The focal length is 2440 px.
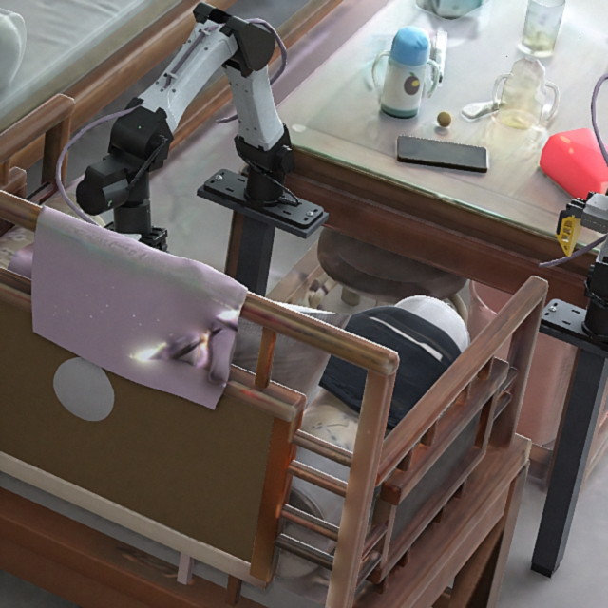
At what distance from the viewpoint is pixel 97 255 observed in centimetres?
317.9

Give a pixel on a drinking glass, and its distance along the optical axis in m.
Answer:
[549,20], 4.564 m

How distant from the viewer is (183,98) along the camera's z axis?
3.686 meters

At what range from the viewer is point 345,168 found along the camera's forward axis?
4.198m

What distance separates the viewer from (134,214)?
369.6 cm

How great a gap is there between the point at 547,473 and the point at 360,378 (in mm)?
937

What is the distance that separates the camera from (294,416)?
3.158 meters

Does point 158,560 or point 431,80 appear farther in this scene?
point 431,80

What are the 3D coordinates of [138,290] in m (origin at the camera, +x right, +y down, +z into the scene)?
(-0.215, -0.018, 3.170)

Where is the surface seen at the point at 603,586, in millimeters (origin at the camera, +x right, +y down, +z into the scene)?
(509, 480, 4145)

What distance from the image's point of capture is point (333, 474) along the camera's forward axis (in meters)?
3.339

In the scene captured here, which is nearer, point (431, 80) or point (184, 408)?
point (184, 408)

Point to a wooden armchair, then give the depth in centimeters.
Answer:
[166,485], 332.9 centimeters

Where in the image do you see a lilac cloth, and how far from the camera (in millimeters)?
(93, 308), 3221 millimeters

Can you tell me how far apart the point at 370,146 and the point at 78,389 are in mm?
1089

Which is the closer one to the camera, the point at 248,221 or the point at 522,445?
the point at 522,445

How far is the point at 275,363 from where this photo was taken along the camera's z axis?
10.640 feet

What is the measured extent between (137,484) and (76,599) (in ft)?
0.804

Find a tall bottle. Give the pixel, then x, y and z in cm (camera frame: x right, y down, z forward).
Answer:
[398,85], at (16.7, -38.4, 430.2)

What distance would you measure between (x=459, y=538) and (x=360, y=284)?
2.968ft

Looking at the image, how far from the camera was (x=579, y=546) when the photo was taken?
166.37 inches

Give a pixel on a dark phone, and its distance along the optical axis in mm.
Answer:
(448, 152), 4243 mm
